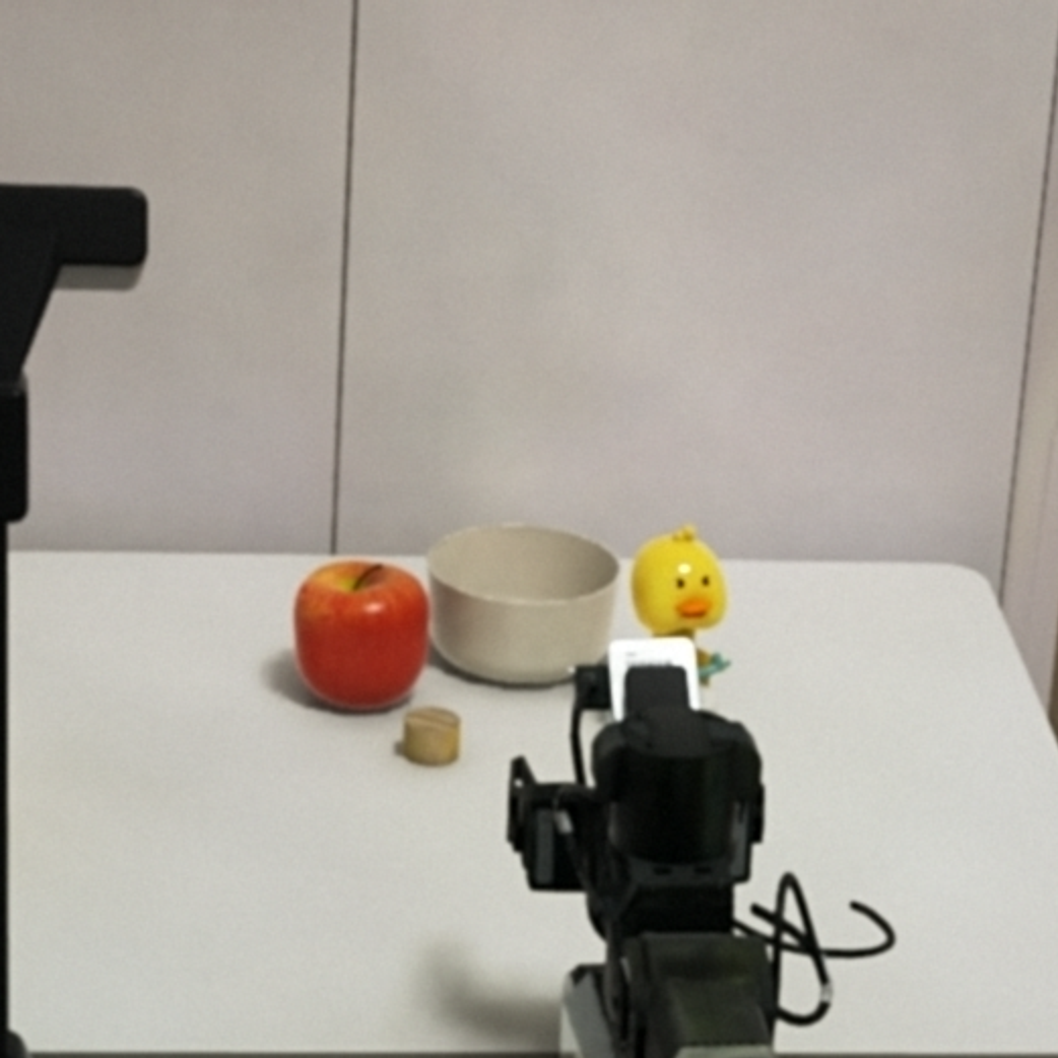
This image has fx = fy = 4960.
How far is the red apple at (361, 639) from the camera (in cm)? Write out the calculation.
Physical size ≈ 8.5 cm
Edges: (361, 560), (361, 708)
Size in the image = 708 − 560 = 148 px
Distance = focal length × physical size / size in the image = 4960 × 8.5 / 148 = 284.9 cm
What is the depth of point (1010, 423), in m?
2.950
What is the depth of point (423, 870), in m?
2.581
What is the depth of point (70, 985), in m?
2.446
